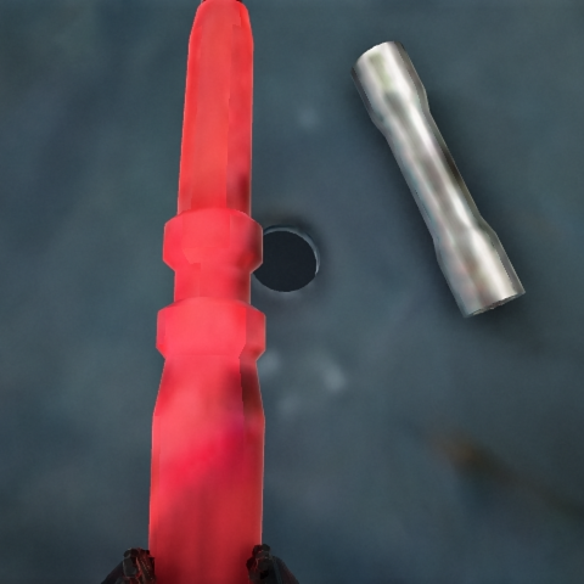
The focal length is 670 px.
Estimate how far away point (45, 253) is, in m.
0.17
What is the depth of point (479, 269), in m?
0.16
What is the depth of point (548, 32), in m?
0.19
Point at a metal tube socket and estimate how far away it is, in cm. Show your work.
Pixel: (397, 80)
Edges: (368, 50), (495, 306)
Size in the image = √((495 - 368)² + (306 - 50)²) = 286 px
Real size ≈ 7.1 cm
Distance = focal length · real size / size in the image = 670 · 7.1 / 286 = 16.6 cm
